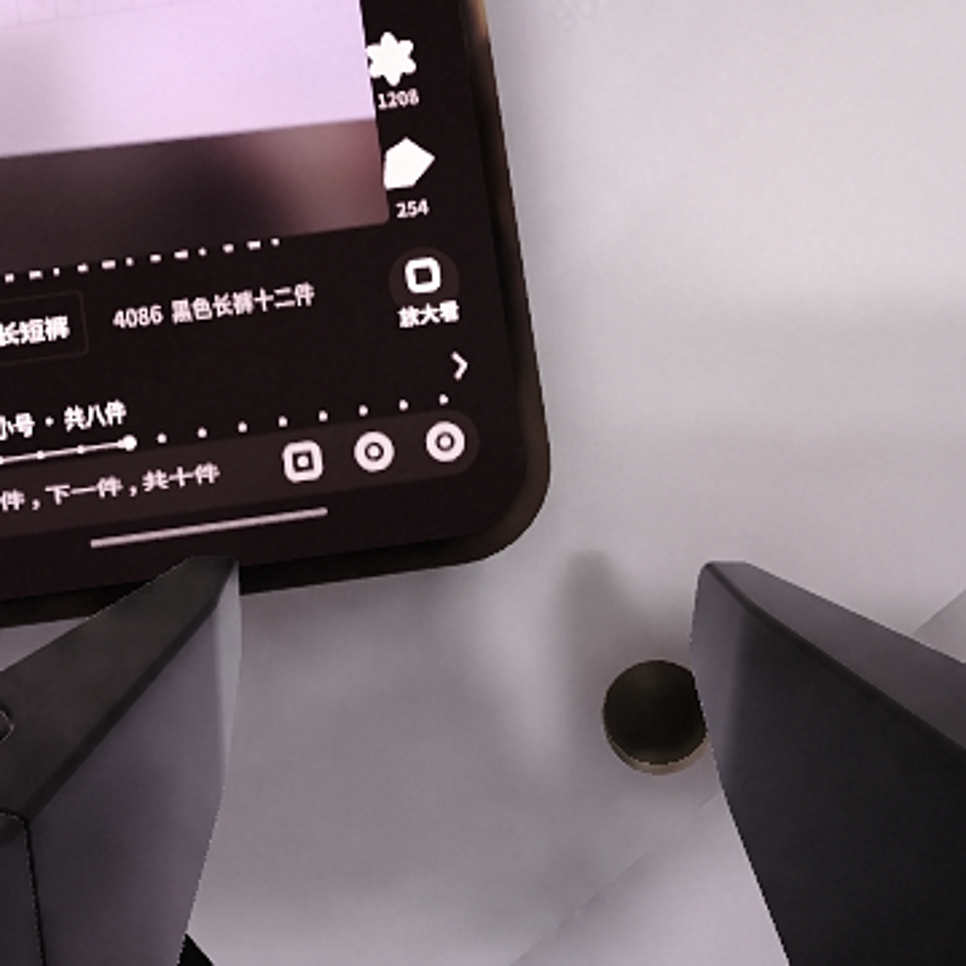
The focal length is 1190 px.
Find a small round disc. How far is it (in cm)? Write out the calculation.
Location: (672, 733)
Edge pixels: (639, 663), (667, 774)
Size in pixels = √((667 - 639)² + (774 - 663)²) = 114 px
Real size ≈ 1.5 cm
Distance = focal length × real size / size in pixels = 1190 × 1.5 / 114 = 15.7 cm
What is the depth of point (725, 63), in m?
0.152
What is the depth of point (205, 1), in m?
0.143
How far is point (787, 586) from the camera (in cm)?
10.1
